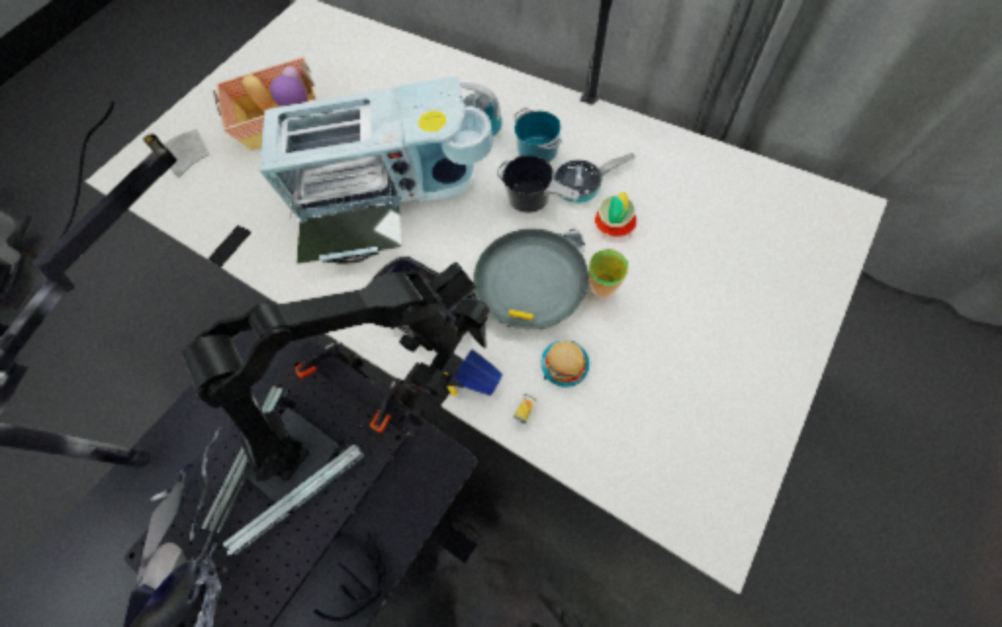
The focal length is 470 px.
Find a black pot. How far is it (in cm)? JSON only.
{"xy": [525, 189], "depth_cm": 115.8}
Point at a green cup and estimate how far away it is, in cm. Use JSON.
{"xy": [603, 269], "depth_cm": 100.7}
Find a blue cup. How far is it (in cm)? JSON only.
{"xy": [484, 375], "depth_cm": 90.1}
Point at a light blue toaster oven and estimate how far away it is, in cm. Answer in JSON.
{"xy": [435, 122], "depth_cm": 99.4}
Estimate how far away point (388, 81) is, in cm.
137.1
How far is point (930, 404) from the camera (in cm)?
156.2
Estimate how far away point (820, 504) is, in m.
1.467
